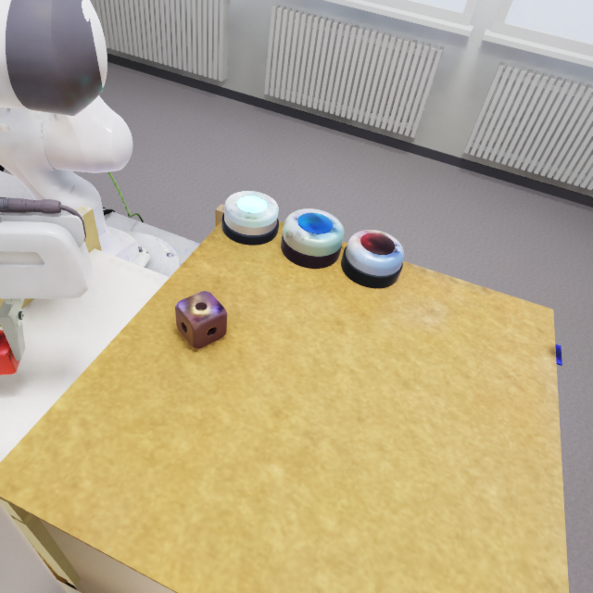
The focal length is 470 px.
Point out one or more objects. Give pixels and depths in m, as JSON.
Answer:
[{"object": "white button", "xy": [258, 212], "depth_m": 0.540}, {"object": "round button", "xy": [379, 245], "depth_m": 0.517}, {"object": "purple block", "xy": [201, 313], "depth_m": 0.415}]

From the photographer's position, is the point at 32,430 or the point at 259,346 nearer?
the point at 32,430

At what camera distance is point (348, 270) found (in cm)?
52.5

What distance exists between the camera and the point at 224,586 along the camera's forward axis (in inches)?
11.69

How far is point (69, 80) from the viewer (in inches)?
13.65

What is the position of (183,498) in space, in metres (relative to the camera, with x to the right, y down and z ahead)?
(-0.080, 0.145, 0.333)

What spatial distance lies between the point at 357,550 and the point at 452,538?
7.2 cm

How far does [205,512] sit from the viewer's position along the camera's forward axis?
1.075ft

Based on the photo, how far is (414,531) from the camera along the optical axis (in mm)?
338

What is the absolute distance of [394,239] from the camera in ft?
1.751

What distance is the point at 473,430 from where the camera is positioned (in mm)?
407

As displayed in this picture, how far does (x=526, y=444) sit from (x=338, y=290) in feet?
0.762

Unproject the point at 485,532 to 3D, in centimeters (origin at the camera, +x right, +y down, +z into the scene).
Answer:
(14.0, 17.4, 34.4)

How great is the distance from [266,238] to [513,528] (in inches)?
14.70

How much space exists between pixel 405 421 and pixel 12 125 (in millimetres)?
754

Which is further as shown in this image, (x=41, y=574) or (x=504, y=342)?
(x=504, y=342)

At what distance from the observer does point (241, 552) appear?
1.025ft

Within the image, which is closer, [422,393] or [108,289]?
[422,393]
